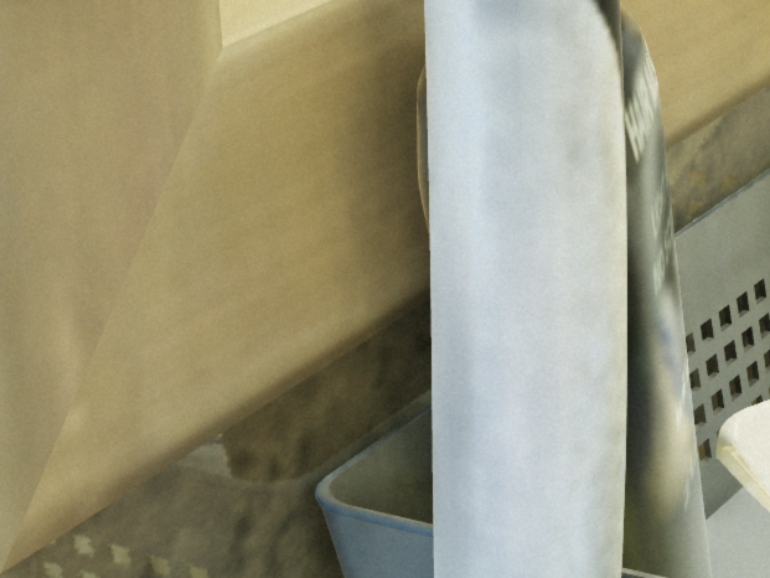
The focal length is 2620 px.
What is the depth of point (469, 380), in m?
0.348
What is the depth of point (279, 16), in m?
0.392
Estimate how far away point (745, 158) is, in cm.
54.5
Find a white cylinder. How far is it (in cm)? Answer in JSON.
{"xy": [544, 63], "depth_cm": 33.0}
